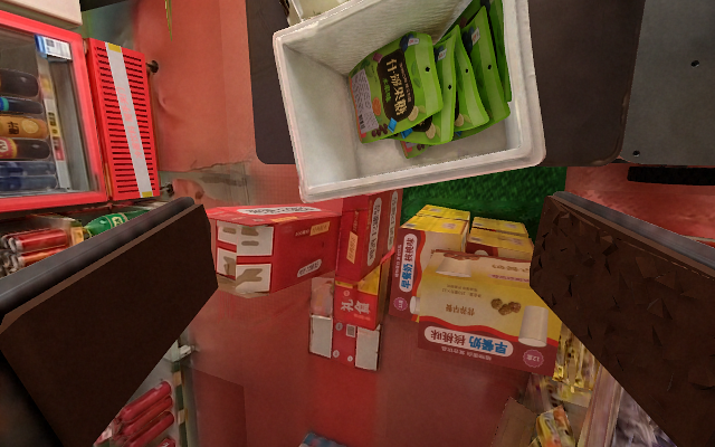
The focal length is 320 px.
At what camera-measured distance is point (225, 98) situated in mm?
1542

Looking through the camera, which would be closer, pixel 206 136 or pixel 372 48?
pixel 372 48

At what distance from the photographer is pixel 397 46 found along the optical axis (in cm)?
42.8

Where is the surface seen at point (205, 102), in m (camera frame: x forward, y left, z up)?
(1.593, 0.748, 0.594)

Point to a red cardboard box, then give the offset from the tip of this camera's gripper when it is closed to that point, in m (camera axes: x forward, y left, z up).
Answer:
(302, 234), offset (0.728, 0.142, -0.021)

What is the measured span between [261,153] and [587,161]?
0.54 meters

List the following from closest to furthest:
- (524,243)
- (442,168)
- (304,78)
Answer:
1. (442,168)
2. (304,78)
3. (524,243)

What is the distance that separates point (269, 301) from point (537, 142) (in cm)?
156.4

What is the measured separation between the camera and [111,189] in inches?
59.47

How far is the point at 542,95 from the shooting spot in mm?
444

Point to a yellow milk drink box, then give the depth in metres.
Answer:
(465, 295), 0.673 metres

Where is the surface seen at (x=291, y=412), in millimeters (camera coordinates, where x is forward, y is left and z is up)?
(1747, 358, -1019)

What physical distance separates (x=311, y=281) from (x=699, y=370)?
1.54 m

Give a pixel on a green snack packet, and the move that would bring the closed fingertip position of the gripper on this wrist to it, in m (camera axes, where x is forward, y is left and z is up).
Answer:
[377, 85], offset (0.376, -0.024, 0.201)

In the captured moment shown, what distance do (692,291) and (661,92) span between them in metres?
0.89

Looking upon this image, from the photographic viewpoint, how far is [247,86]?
1482 mm

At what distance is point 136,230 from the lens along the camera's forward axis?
6.2cm

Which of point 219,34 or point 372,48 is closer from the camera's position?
point 372,48

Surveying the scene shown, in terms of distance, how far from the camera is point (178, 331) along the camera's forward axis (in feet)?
0.23

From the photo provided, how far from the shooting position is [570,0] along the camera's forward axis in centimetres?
41.4
